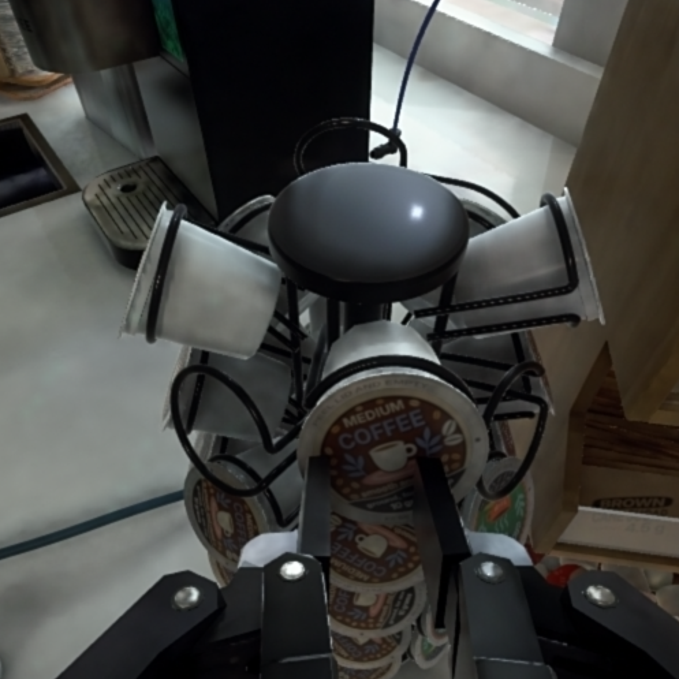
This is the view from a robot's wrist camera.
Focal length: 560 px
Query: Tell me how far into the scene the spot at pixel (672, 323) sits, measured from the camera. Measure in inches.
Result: Maybe 7.4 inches.
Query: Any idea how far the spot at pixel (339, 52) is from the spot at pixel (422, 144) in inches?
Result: That's roughly 11.4 inches.
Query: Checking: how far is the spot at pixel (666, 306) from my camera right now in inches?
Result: Looks like 7.6 inches.
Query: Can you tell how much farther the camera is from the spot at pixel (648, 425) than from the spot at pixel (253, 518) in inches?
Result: 4.0 inches more distance.
